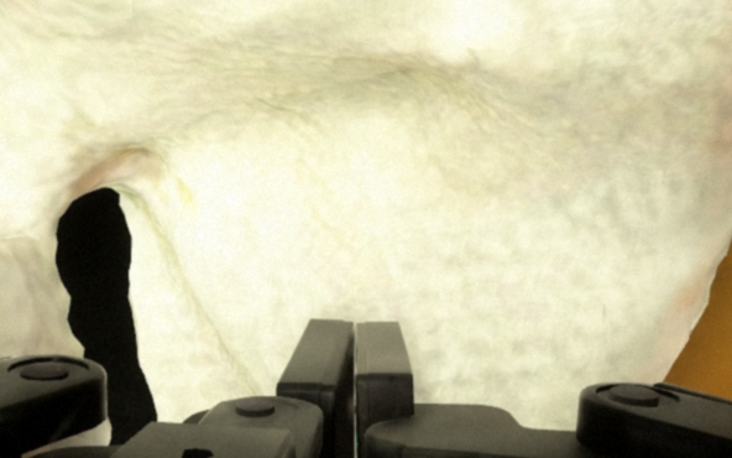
[request] Tell me how far into the scene point (x=50, y=343) sits, measured from the camera. Use centimeters.
[reply] 14.4 cm
[request] What's the depth to point (x=99, y=145) (centimeters)?
[reply] 15.1 cm
[request] Work out how far point (x=456, y=206) is from the camera's viewpoint. Use centimeters.
[reply] 16.2 cm
